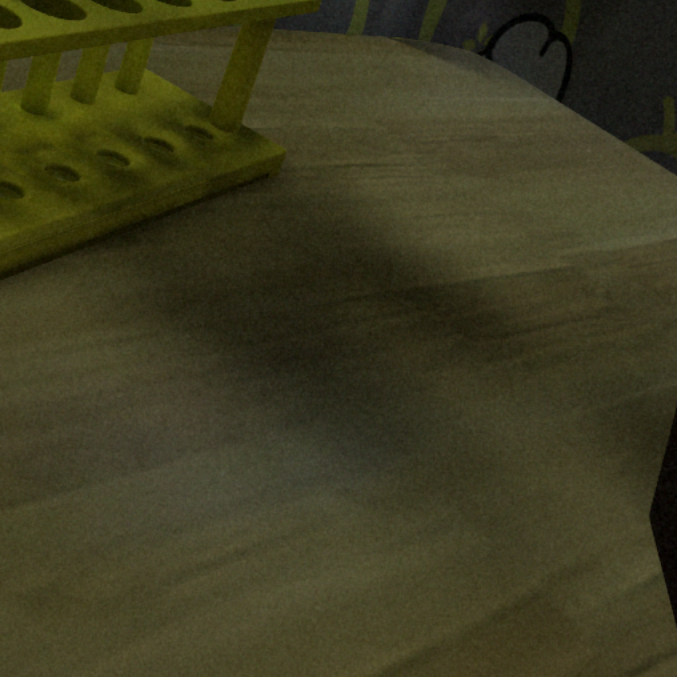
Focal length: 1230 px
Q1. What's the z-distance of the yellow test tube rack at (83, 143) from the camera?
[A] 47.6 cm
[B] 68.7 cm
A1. A

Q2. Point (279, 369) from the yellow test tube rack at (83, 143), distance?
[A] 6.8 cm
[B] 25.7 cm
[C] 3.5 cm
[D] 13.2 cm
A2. D

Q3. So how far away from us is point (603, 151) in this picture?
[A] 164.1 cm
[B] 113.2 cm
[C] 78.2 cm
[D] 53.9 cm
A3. C

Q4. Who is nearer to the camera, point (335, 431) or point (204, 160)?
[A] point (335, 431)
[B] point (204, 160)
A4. A

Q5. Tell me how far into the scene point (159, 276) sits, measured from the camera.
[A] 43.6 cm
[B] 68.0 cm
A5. A

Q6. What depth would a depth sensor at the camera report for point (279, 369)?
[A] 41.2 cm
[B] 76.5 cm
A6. A

